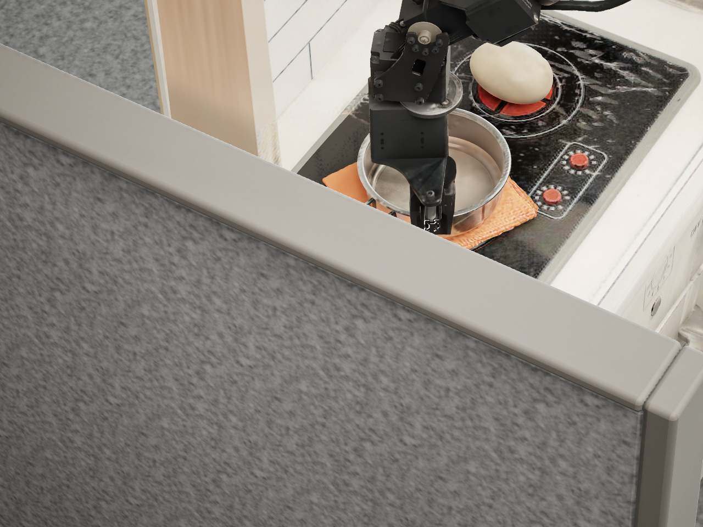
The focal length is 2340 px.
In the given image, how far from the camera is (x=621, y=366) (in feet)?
3.686

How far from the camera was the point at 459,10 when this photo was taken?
1320mm

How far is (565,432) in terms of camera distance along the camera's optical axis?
3.824ft

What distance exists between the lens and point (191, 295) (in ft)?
4.192

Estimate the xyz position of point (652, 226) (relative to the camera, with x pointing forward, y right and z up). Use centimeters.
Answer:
(151.6, 19.5, 2.4)

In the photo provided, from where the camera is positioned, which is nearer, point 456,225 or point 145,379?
point 145,379

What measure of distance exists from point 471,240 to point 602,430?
0.374 meters

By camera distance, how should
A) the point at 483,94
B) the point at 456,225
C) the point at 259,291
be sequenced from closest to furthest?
the point at 259,291 → the point at 456,225 → the point at 483,94

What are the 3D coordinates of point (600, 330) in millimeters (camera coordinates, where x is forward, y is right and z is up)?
(1139, 121, -33)

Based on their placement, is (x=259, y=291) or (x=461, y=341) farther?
(x=259, y=291)

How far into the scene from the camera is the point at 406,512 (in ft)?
4.298

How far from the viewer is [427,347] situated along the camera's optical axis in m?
1.182

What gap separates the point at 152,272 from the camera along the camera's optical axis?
128.4 centimetres

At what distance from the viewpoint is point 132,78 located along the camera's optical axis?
253.5cm

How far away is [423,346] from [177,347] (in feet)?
0.648

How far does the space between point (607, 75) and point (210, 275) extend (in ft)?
1.480

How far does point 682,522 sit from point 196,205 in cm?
29.9

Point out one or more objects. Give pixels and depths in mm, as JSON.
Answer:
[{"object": "potato", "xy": [533, 78], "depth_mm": 1559}]
